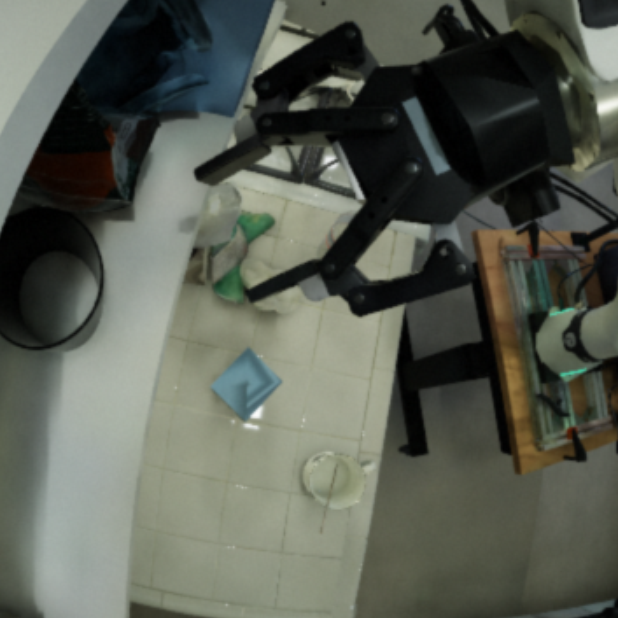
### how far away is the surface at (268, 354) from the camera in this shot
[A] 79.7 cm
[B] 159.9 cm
[A]

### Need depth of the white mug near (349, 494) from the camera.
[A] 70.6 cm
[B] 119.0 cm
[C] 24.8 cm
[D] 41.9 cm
[A]

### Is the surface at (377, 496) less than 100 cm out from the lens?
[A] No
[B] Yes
[A]

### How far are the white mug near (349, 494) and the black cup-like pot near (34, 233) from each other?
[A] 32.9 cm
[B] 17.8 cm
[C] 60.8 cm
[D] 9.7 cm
[C]

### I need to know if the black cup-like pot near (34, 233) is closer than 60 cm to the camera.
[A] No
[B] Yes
[B]

